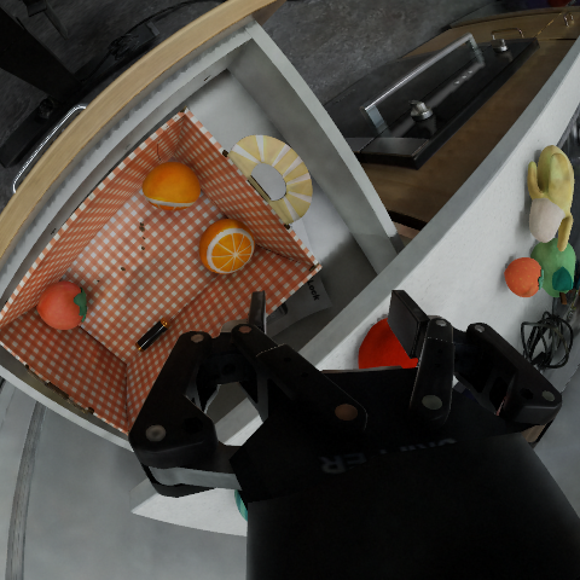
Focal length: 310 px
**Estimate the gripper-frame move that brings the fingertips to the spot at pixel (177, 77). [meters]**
left 0.101 m, up 0.144 m, forward 0.074 m

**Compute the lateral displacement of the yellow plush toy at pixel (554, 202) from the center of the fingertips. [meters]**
right 0.291 m

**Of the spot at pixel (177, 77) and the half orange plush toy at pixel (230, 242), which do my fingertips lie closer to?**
the half orange plush toy at pixel (230, 242)

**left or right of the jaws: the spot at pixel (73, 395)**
left

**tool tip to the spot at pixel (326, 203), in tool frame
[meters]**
right 0.038 m, up 0.025 m, forward 0.226 m

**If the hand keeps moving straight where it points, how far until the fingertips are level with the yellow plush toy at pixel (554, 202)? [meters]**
~0.101 m

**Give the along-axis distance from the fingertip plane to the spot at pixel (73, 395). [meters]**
~0.028 m

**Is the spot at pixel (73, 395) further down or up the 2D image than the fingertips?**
down

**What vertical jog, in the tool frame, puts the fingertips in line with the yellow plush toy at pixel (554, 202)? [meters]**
up 0.071 m

